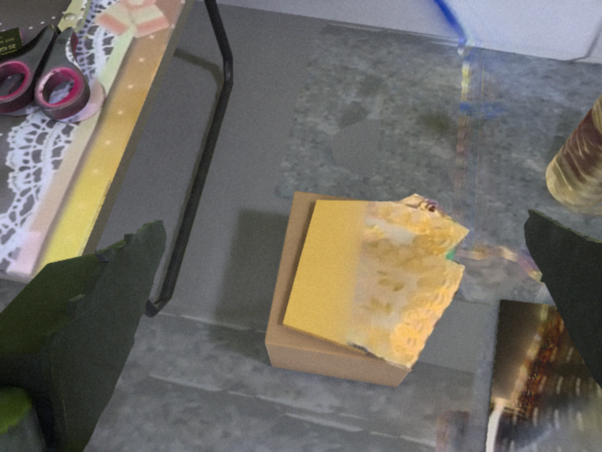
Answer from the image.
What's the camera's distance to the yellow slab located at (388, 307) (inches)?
From the viewpoint of this photo, the yellow slab located at (388, 307) is 15.8 in away.

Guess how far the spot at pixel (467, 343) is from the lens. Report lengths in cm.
Along the camera's viewing axis, the spot at pixel (467, 343) is 47.8 cm out.

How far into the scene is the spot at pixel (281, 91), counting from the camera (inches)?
In camera coordinates, the spot at pixel (281, 91) has a depth of 24.2 in.

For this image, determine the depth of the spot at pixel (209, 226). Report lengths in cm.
In camera coordinates, the spot at pixel (209, 226) has a depth of 53.7 cm.

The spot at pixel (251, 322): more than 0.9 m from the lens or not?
nope

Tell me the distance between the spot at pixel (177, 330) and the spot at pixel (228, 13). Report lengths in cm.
The spot at pixel (228, 13) lies at a distance from the spot at pixel (177, 330) of about 40.9 cm.

